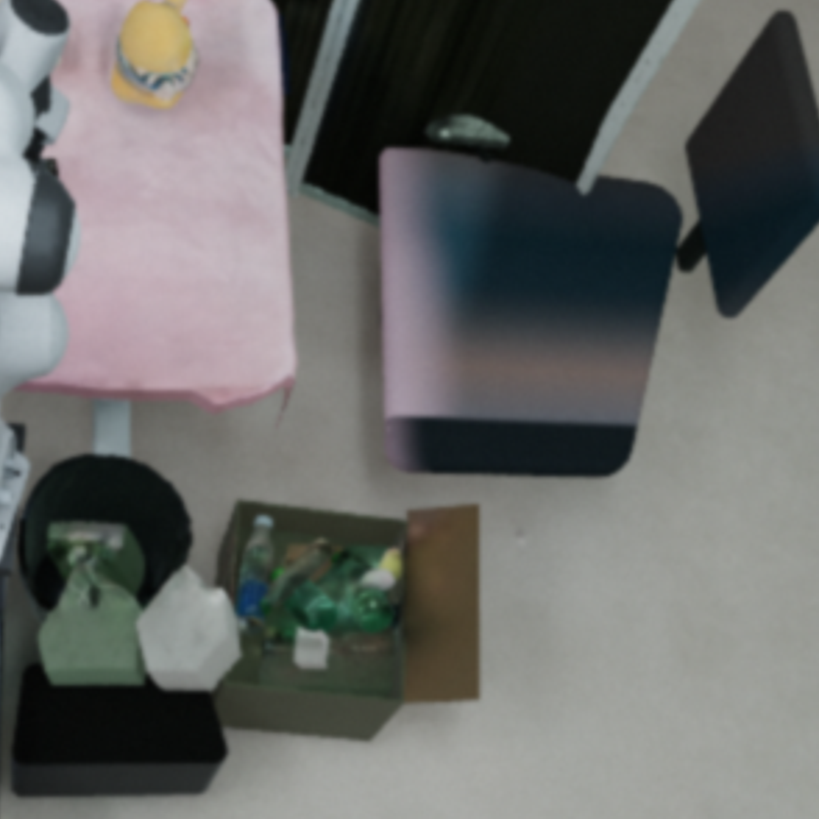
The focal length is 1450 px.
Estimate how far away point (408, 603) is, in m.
2.443
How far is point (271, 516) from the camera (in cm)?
250.6
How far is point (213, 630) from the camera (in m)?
2.260
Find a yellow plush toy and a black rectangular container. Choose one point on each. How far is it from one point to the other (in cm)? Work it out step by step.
Yellow plush toy: at (162, 32), depth ≈ 205.1 cm
Black rectangular container: at (110, 703), depth ≈ 227.9 cm
Gap in the image plane ≈ 99.3 cm
Depth gap = 227.9 - 205.1 = 22.8 cm
Distance = sqrt(gap in the image plane^2 + depth gap^2) = sqrt(99.3^2 + 22.8^2) = 101.9 cm
